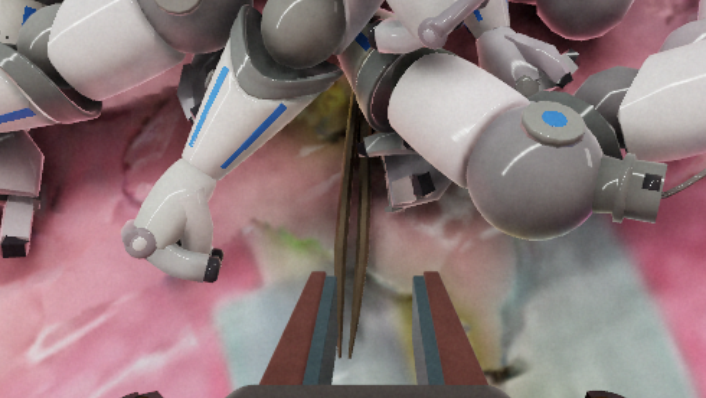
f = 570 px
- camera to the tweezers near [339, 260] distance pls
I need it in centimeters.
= 19.3
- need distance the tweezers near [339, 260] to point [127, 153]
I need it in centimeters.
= 8.8
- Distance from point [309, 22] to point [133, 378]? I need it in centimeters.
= 13.0
